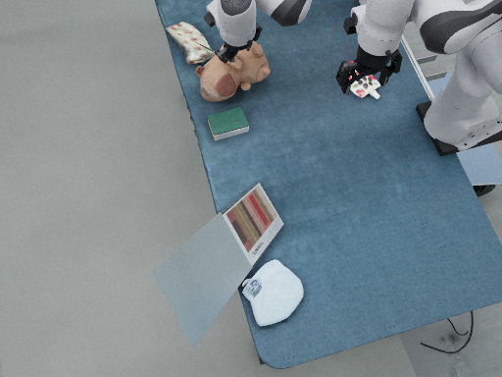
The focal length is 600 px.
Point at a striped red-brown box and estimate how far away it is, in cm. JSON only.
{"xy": [234, 247], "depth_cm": 153.9}
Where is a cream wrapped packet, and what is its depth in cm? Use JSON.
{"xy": [188, 32], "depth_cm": 186.7}
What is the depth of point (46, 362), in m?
2.14
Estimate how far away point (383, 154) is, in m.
1.71
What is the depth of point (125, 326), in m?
2.20
